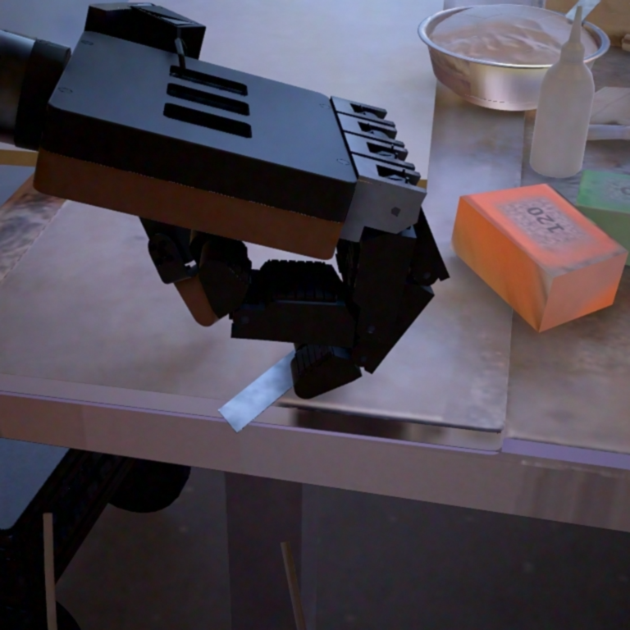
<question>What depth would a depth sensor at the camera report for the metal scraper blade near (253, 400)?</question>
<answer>Around 0.522 m</answer>
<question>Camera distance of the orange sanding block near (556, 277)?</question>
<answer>Around 0.562 m</answer>
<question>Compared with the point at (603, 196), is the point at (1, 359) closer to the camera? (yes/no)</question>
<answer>Yes</answer>
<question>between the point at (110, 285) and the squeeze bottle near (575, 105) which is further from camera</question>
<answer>The squeeze bottle near (575, 105)</answer>
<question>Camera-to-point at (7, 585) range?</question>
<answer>Around 1.048 m</answer>
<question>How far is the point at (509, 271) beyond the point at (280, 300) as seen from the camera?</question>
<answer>Around 0.166 m</answer>
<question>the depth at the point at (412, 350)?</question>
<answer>Around 0.562 m</answer>
